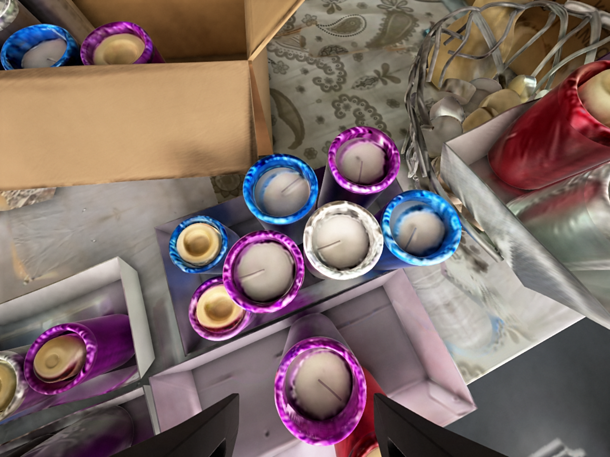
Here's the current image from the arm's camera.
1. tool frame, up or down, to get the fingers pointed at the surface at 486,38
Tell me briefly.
Go up.
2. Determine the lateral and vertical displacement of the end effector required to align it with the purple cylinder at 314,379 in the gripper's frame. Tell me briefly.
Move the gripper 5 mm right and 14 mm down.
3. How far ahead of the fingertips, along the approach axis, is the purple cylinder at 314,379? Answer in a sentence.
The forward distance from the fingertips along the tool axis to the purple cylinder at 314,379 is 43 mm.
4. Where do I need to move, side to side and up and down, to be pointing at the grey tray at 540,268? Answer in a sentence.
You point straight at the grey tray at 540,268 after moving 128 mm right and 54 mm up.
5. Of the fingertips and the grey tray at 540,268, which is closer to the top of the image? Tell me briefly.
The grey tray at 540,268 is closer to the top edge than the fingertips.
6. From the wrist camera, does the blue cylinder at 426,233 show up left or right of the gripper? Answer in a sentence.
To center on the blue cylinder at 426,233, the arm must translate right.
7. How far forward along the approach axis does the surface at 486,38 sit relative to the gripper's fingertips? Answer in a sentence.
Along the gripper's pointing direction, the surface at 486,38 lies ahead of the fingertips by 107 mm.
